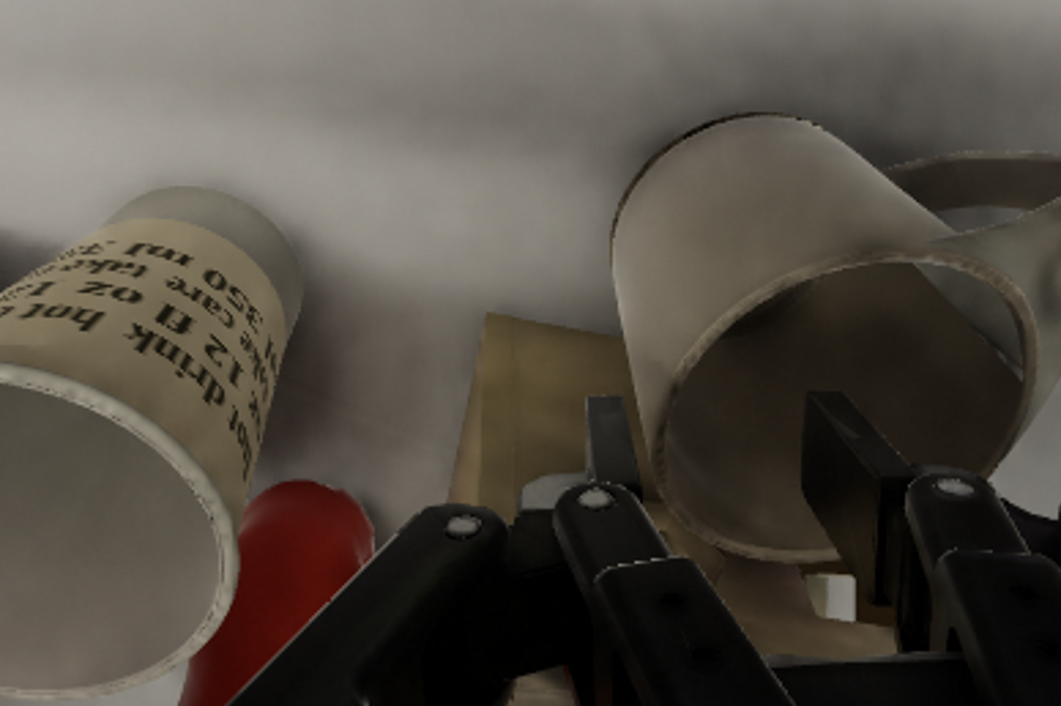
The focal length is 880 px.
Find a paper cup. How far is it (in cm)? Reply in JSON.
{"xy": [34, 565], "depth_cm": 21.5}
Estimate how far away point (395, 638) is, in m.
0.096
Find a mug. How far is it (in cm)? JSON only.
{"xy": [892, 316], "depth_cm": 24.6}
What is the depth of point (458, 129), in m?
0.264
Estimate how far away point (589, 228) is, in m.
0.280
